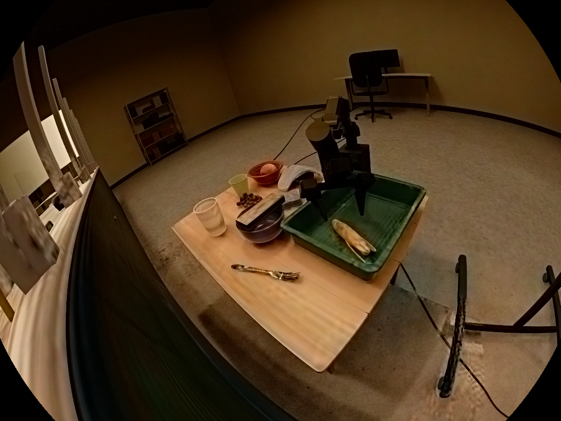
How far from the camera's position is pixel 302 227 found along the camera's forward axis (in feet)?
1.915

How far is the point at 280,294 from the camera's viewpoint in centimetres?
44.8

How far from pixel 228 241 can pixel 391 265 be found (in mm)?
475

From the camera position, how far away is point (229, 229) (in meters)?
0.702

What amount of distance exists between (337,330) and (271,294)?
0.172 m

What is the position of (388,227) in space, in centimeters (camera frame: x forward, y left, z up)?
(51.4, -28.6, -4.4)

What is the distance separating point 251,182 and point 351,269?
67.5 cm

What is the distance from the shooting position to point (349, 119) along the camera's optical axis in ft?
2.681

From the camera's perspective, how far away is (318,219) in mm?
619

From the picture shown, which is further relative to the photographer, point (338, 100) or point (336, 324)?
point (338, 100)

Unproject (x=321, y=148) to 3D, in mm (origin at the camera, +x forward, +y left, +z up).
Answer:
(470, -94, 143)

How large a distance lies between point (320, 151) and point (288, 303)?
353mm

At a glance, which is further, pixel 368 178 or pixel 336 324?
pixel 368 178

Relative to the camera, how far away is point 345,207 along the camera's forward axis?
63.2 cm

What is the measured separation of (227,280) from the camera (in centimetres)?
51.7

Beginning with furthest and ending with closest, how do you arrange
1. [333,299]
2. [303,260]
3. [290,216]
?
1. [290,216]
2. [303,260]
3. [333,299]

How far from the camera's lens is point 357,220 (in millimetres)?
571
